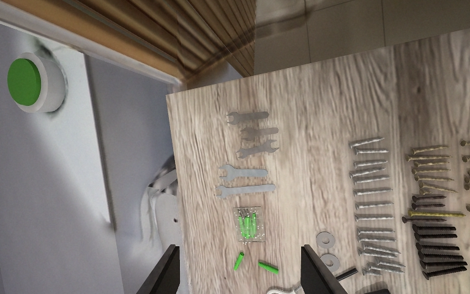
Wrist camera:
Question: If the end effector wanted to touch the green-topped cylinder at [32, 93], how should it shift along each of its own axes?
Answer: left: 24.2cm, up: 14.5cm and forward: 9.2cm

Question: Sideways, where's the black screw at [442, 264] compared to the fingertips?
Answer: right: 22.0cm

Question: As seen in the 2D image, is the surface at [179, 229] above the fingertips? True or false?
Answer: true

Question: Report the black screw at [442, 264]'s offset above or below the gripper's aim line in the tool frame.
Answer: down: 4.4cm

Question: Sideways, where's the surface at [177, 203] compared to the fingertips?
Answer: left: 9.3cm

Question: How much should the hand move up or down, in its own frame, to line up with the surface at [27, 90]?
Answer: up: 14.8cm

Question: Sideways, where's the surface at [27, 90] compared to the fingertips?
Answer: left: 24.8cm

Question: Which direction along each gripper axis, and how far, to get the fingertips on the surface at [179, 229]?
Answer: left: 9.1cm, down: 5.1cm and forward: 15.6cm

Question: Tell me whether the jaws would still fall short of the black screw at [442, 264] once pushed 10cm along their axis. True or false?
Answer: false

